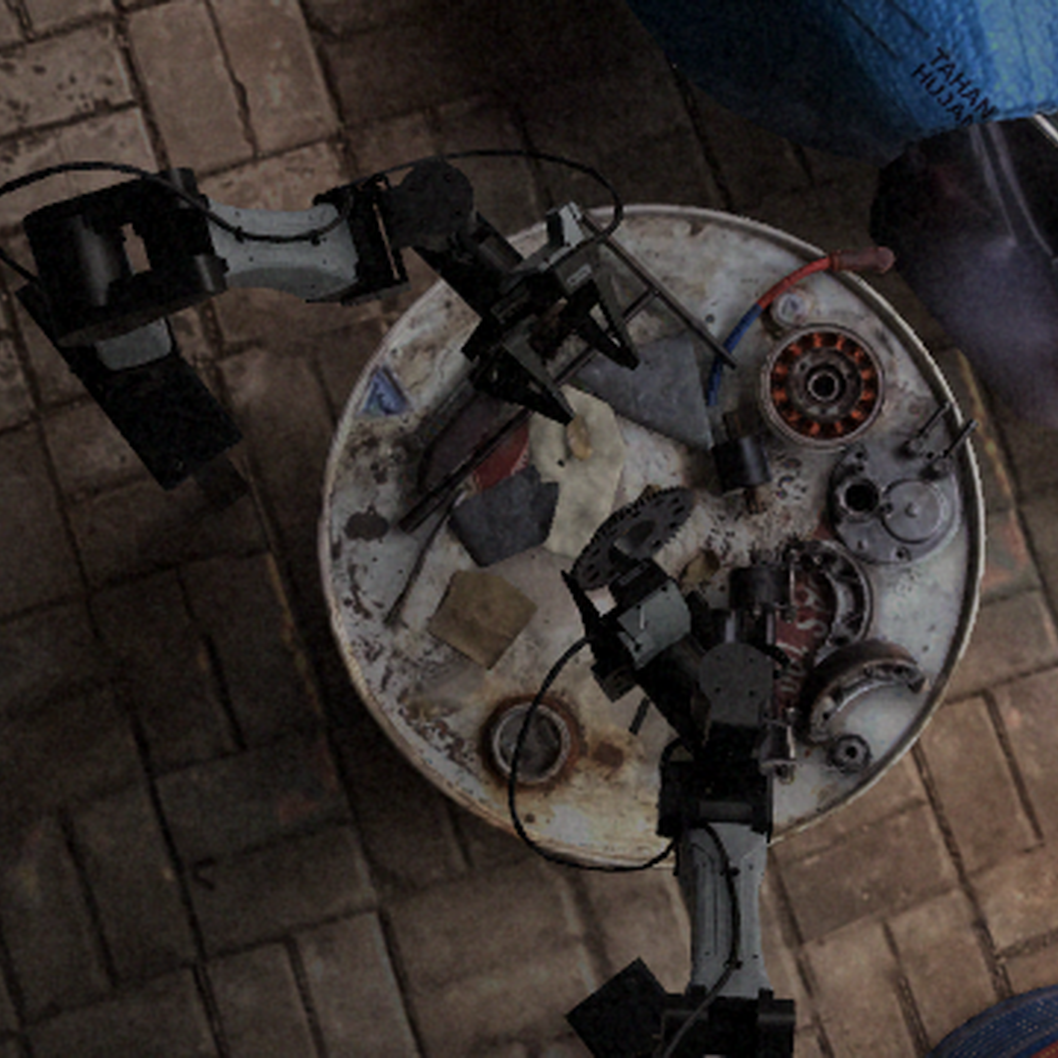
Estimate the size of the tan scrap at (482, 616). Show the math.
Physical size ≈ 7.3 cm
Opposite edges: (444, 591), (517, 640)
Apparent size = √((517 - 444)² + (640 - 591)²) = 88 px
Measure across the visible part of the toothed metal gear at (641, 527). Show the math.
Physical size ≈ 11.6 cm
Opposite edges: (574, 578), (691, 491)
Apparent size = √((691 - 574)² + (578 - 491)²) = 146 px
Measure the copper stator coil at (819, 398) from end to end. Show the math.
Physical size ≈ 11.0 cm
Opposite edges: (819, 323), (819, 451)
Apparent size = 451 - 323 = 128 px
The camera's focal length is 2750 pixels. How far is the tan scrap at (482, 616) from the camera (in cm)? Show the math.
Distance = focal length × physical size / apparent size = 2750 × 7.3 / 88 = 228.1 cm
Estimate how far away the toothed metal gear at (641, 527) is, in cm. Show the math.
Distance = focal length × physical size / apparent size = 2750 × 11.6 / 146 = 218.5 cm
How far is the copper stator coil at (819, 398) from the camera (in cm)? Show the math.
Distance = focal length × physical size / apparent size = 2750 × 11.0 / 128 = 236.3 cm
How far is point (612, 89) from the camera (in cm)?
324.5
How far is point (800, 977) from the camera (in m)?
3.199
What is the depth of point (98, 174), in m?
3.172
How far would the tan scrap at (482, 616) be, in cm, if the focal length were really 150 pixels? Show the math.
Distance = focal length × physical size / apparent size = 150 × 7.3 / 88 = 12.4 cm
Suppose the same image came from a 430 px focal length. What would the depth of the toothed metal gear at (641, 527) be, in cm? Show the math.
Distance = focal length × physical size / apparent size = 430 × 11.6 / 146 = 34.2 cm
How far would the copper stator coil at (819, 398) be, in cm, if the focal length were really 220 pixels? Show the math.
Distance = focal length × physical size / apparent size = 220 × 11.0 / 128 = 18.9 cm
